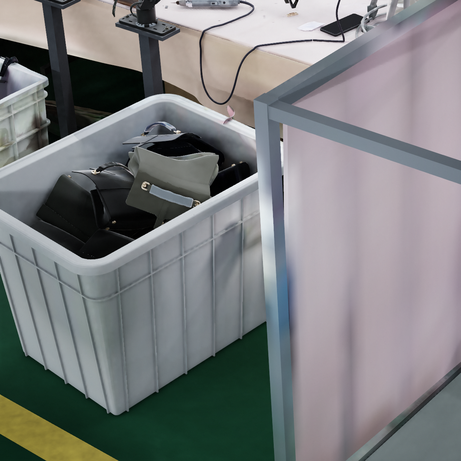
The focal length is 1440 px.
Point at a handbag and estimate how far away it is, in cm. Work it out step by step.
Position in the image: (179, 178)
Edge pixels: (132, 186), (210, 194)
Apparent size = √((210 − 132)² + (194 − 186)²) = 78 px
Physical size ≈ 22.5 cm
Distance from the camera = focal length × physical size / apparent size = 1440 × 22.5 / 78 = 415.4 cm
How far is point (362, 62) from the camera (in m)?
3.162
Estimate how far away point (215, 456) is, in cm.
403.8
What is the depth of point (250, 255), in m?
4.342
